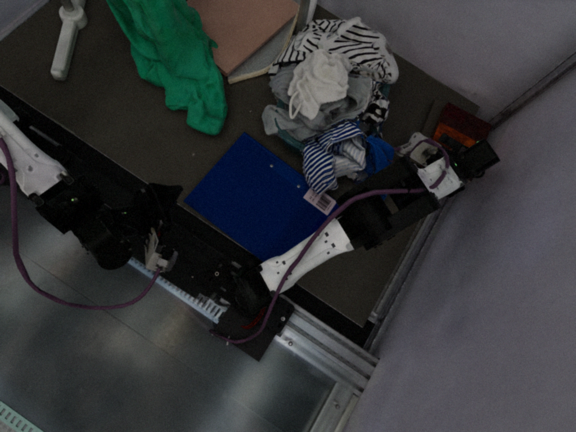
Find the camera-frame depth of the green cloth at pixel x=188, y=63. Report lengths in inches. Maybe 34.7 inches.
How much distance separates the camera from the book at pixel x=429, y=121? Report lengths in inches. That's 39.6 inches.
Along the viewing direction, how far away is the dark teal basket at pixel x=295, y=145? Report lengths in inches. It's 33.6 inches away.
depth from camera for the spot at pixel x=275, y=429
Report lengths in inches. 30.1 inches or so.
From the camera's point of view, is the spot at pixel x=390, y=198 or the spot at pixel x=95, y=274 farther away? The spot at pixel x=390, y=198.
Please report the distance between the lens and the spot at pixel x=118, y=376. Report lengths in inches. It's roughly 29.6 inches from the lens.
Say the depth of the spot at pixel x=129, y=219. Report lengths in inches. Its depth is about 26.5 inches.
